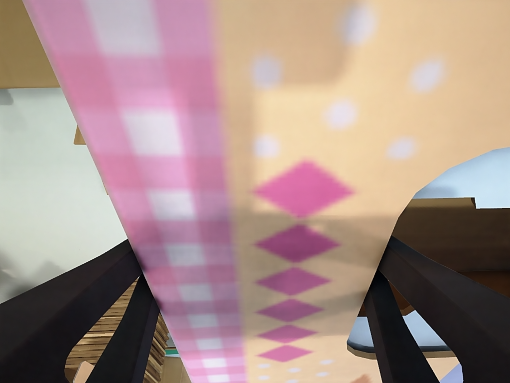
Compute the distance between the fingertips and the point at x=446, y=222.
about 16.0 cm
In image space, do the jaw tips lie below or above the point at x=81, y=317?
above
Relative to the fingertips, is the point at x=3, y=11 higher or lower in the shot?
higher
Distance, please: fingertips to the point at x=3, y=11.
about 36.0 cm
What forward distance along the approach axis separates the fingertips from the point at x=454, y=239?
about 8.2 cm
